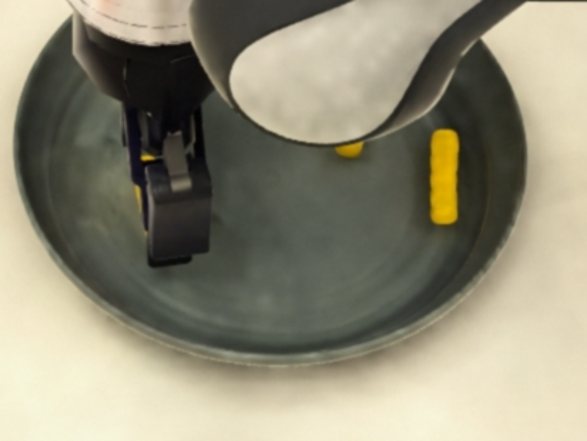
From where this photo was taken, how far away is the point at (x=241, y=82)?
1.00 m
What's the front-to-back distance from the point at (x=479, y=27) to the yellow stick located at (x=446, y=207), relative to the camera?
0.33 m
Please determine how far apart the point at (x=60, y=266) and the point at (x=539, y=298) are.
0.23 m
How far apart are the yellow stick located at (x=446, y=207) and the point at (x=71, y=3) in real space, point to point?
0.25 m
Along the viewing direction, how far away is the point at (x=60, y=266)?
1.26 m
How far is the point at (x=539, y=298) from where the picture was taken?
1.31 m
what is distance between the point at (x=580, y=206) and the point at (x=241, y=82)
0.37 m
